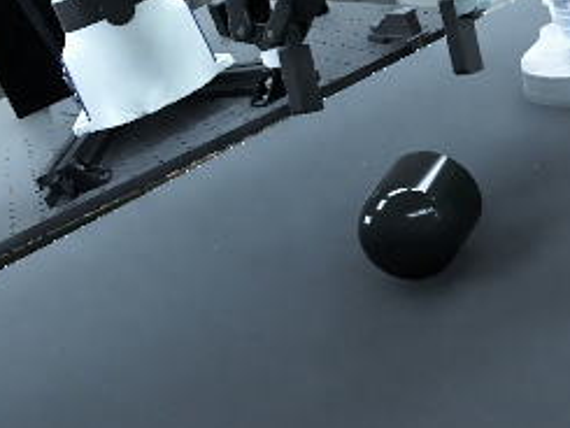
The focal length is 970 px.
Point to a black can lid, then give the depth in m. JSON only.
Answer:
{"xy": [433, 231], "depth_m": 0.457}

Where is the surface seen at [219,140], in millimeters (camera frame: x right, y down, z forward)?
(-61, -69, 902)

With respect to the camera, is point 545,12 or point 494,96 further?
point 545,12

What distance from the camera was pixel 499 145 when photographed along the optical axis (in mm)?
608

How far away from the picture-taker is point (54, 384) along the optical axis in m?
0.550

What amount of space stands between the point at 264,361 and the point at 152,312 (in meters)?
0.133

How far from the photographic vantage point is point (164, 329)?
559mm

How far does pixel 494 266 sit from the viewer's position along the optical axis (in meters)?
0.470

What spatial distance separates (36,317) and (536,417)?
0.404m

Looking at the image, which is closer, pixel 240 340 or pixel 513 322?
pixel 513 322

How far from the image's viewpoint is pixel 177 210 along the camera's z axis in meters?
0.757

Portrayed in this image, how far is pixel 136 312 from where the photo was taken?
1.965 feet

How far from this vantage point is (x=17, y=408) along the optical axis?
0.542 meters

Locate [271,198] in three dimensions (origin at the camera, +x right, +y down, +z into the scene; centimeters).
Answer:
(-1.0, -1.1, 69.2)

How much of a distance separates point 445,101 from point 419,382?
0.368 metres

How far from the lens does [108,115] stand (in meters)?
0.988

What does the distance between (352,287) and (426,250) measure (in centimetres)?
6.3
